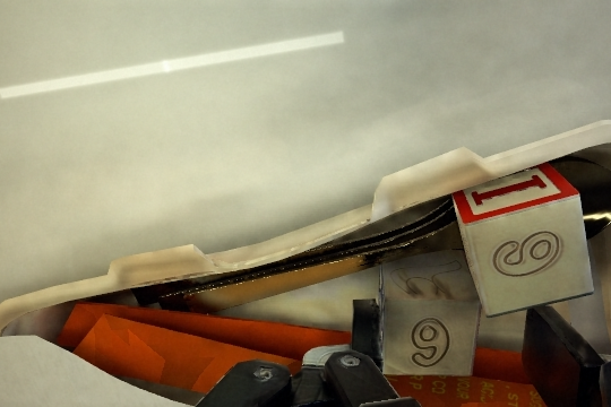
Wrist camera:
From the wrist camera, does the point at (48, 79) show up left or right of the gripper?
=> left
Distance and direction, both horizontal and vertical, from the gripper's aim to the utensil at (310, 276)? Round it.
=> left by 4 cm, then up by 1 cm
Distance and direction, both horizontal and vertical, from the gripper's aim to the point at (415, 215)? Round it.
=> left by 1 cm, then up by 3 cm
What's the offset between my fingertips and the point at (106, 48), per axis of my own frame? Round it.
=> left by 11 cm, then up by 9 cm, then forward by 1 cm
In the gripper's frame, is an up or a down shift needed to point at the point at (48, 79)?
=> up
